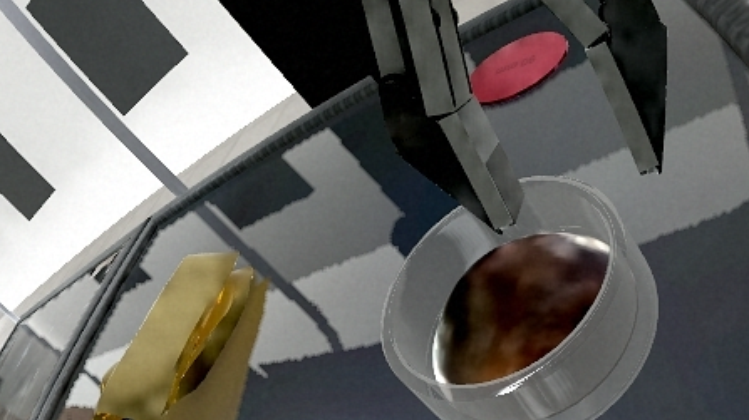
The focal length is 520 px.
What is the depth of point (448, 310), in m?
0.224
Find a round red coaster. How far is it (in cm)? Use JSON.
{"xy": [523, 66], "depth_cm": 37.7}
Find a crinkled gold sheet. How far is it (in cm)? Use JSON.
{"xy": [168, 347], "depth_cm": 33.2}
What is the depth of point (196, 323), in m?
0.347
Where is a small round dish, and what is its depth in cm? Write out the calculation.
Pixel: (542, 340)
Endpoints: (430, 408), (621, 217)
Size in the image = √((621 - 430)² + (408 - 217)²) = 270 px
Actual size ≈ 9.4 cm
Depth = focal length · actual size / size in the image = 520 · 9.4 / 270 = 18.1 cm
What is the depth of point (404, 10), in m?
0.135
